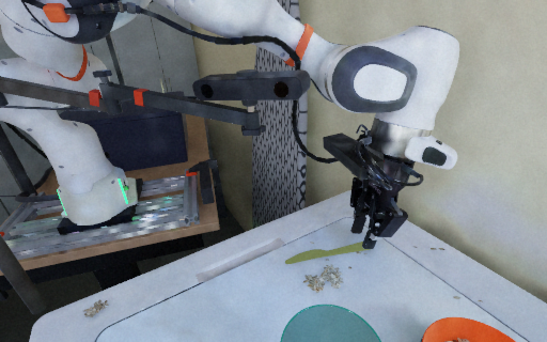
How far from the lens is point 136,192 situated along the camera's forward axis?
31.39 inches

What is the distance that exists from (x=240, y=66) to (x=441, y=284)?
1.14 metres

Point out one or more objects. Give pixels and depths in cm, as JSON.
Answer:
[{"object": "green plastic knife", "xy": [348, 248], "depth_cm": 51.7}, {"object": "spilt oats", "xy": [326, 274], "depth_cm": 46.8}]

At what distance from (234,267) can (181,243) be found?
31.6cm

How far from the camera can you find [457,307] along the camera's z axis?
16.18 inches

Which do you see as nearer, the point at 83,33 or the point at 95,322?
the point at 83,33

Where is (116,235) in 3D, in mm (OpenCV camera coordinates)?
(-403, 166, 709)

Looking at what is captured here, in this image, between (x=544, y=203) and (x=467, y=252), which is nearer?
(x=544, y=203)

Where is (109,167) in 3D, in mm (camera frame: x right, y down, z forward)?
(-421, -10, 707)

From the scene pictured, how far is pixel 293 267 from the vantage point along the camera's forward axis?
49.2cm

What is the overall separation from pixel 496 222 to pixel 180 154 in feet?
3.19

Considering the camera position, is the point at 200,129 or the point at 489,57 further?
the point at 200,129

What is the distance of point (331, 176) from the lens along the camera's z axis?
2.922 ft

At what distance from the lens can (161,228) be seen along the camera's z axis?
2.402 ft

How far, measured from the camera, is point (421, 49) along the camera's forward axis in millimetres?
362

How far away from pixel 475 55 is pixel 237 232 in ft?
5.74

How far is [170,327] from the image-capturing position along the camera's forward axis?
407 mm

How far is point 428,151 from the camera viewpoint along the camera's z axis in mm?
396
